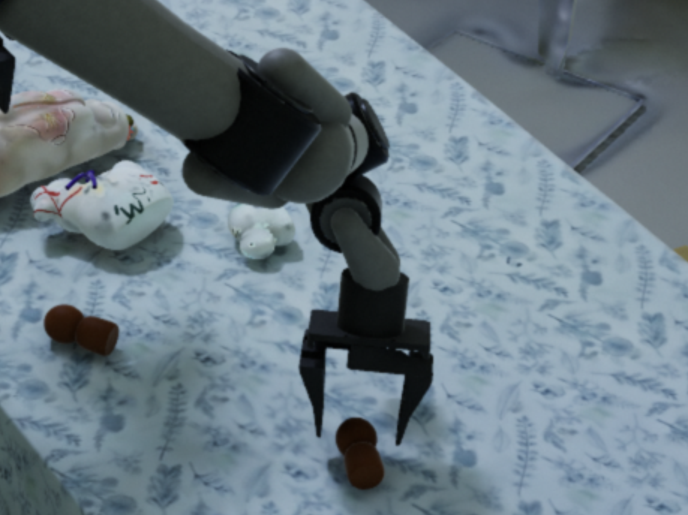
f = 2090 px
Prompt: Depth to the small white figurine @ (270, 231), please. In m, please.
Response: 2.01

Prompt: Find the depth of the small brown figurine @ (360, 436). In m, please.
Response: 1.76

Prompt: Work out how far the point at (53, 216) is from the camera's viewpoint. In m, please.
Response: 2.00

Prompt: What's the camera depth reading for the point at (293, 114)? In m, please.
Response: 1.39

Prompt: The point at (146, 113) vs the point at (240, 208), which is nearer the lens?
Response: point at (146, 113)

Prompt: What is the distance between the camera and the point at (108, 18)? In m, please.
Response: 1.32

